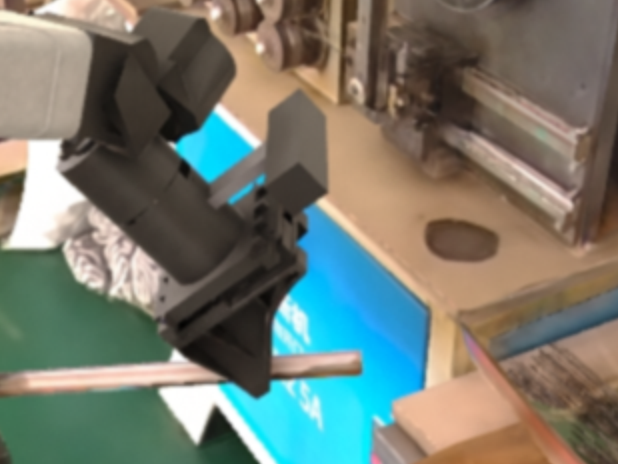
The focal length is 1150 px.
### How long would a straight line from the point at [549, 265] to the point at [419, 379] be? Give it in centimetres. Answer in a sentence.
The 3D distance between the point at [549, 265] and the point at [419, 379] comes to 17.7cm.

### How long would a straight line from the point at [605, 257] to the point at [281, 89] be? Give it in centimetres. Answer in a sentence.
The 3D distance between the point at [605, 257] and the point at [281, 89] comes to 46.7cm.

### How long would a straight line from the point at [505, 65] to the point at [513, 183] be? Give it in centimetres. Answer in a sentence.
The 3D distance between the point at [505, 65] and the point at [513, 183] comes to 11.6cm.

